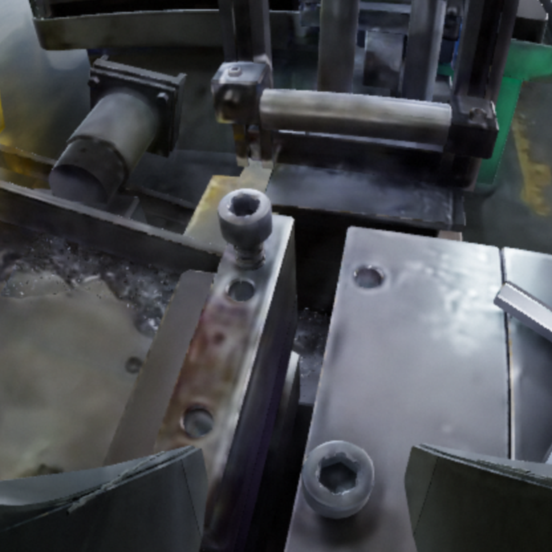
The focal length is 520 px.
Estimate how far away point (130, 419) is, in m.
0.169
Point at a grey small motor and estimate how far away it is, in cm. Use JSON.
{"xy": [109, 150], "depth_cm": 72.7}
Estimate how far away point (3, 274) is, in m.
0.555
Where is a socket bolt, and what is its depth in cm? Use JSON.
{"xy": [340, 481], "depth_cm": 11.0}
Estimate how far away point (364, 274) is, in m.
0.166
